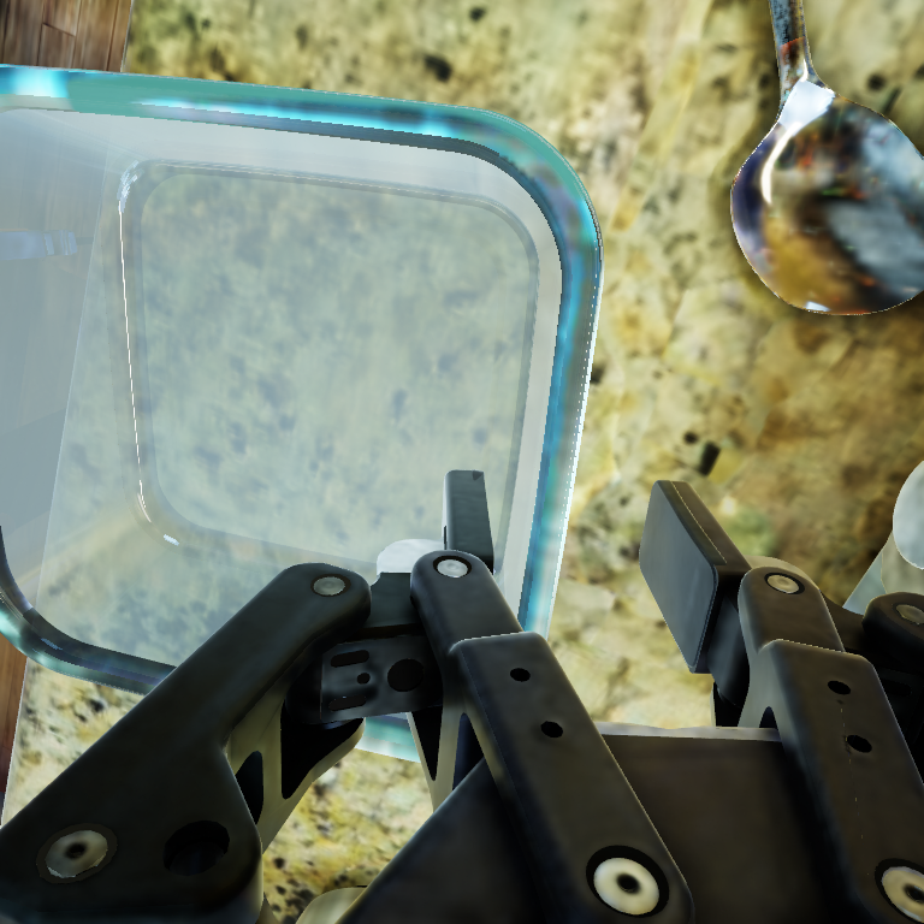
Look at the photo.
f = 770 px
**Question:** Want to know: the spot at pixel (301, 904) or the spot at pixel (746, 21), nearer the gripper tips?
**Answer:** The spot at pixel (746, 21)

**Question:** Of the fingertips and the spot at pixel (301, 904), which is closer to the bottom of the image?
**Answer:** The spot at pixel (301, 904)

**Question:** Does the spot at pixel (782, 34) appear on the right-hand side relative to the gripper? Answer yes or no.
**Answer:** Yes

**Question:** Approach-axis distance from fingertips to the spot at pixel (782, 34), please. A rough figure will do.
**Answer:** Approx. 5 cm

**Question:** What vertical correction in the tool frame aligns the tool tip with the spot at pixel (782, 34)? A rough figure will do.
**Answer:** Up by 9 cm

